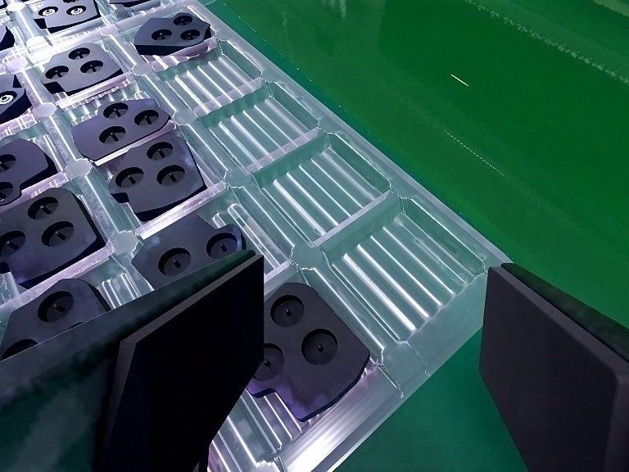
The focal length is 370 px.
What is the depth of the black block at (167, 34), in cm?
23.5
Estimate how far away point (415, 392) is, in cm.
13.9
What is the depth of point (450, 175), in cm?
19.8
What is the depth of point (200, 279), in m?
0.068
